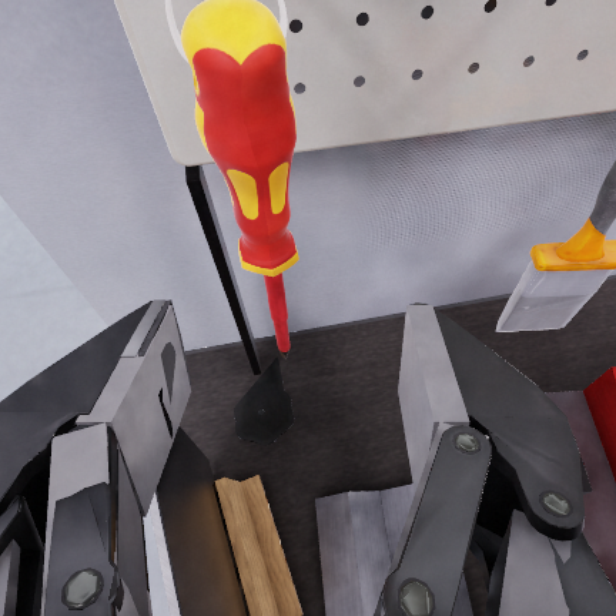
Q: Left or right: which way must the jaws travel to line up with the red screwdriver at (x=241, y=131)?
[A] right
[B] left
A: [B] left
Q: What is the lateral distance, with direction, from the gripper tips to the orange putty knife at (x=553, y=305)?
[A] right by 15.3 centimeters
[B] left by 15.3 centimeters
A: [A] right by 15.3 centimeters
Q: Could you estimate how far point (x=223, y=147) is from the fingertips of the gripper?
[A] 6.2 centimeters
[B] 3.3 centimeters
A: [A] 6.2 centimeters
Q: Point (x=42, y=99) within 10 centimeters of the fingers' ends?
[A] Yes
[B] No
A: [B] No
